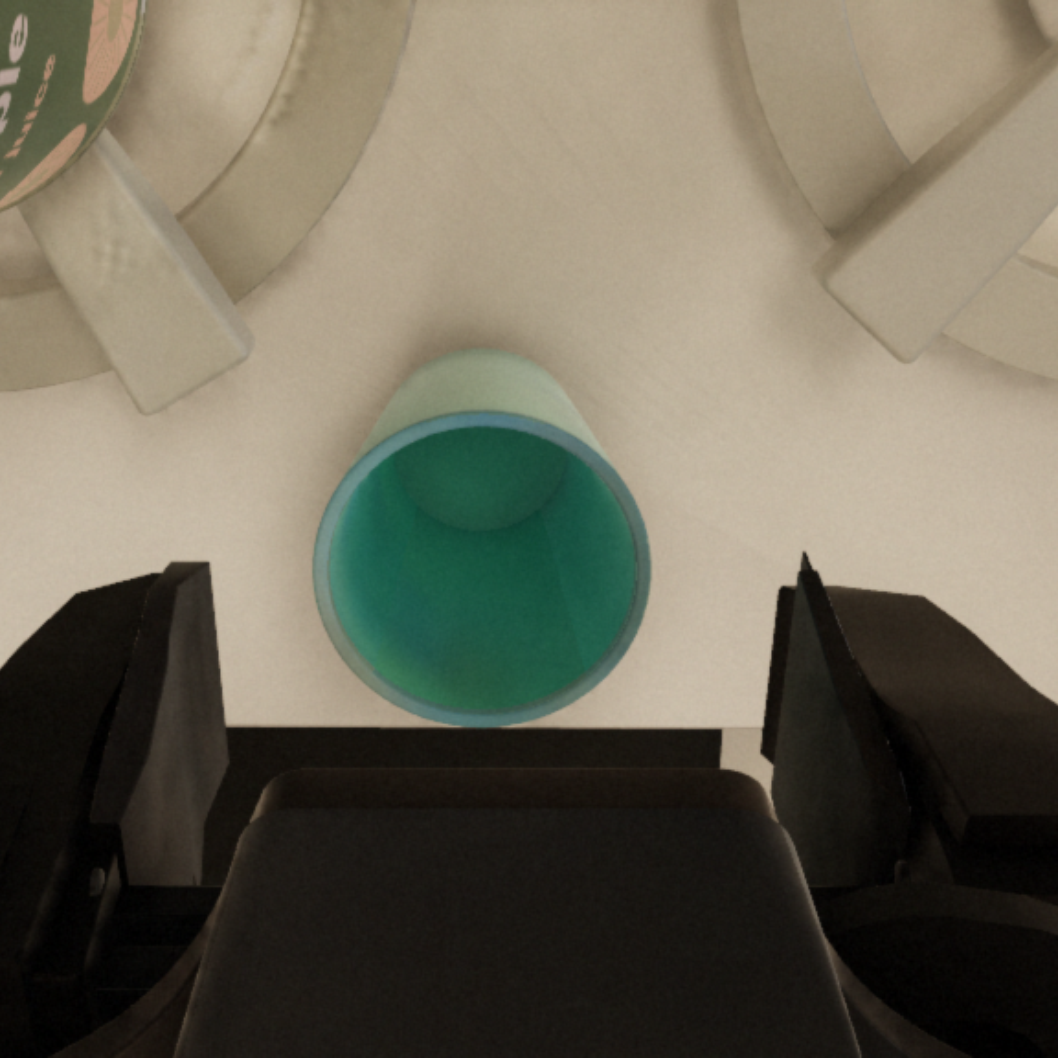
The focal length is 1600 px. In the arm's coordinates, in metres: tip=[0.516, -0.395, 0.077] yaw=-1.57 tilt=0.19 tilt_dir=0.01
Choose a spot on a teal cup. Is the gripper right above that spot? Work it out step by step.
Teal cup: pixel (419, 570)
Where the gripper would land: (486, 405)
Error right in the image ≈ -0.009 m
Error up in the image ≈ -0.019 m
Image right, in the arm's axes = (cos(yaw), sin(yaw)) = (cos(-1.57), sin(-1.57)) = (0.001, -1.000)
Image up, in the arm's axes = (-sin(yaw), cos(yaw)) = (1.000, 0.001)
Move = error right · image right + error up · image up = -0.009 · (0.001, -1.000) + (-0.019) · (1.000, 0.001) = (-0.019, 0.009) m
Goal = tip + move = (0.516, -0.395) + (-0.019, 0.009) = (0.497, -0.386) m
Distance to move = √((-0.019)² + 0.009²) = 0.021 m
Lined up (within 0.02 m)? 0.021 ≥ 0.02, so no
